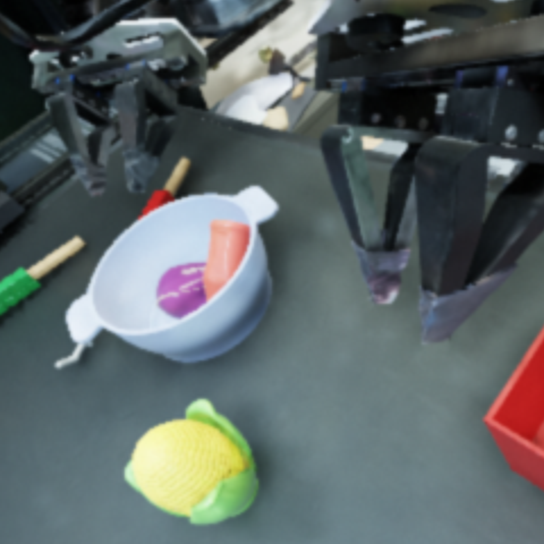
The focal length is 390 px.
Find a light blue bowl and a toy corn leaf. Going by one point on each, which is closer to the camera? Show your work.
Light blue bowl: at (132, 311), depth ~ 29.5 cm
Toy corn leaf: at (234, 490), depth ~ 17.5 cm
Compare the depths: 17.5 < 29.5
Answer: toy corn leaf
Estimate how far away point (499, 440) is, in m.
0.170
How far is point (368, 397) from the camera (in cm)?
22.8
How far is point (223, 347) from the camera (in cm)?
26.9
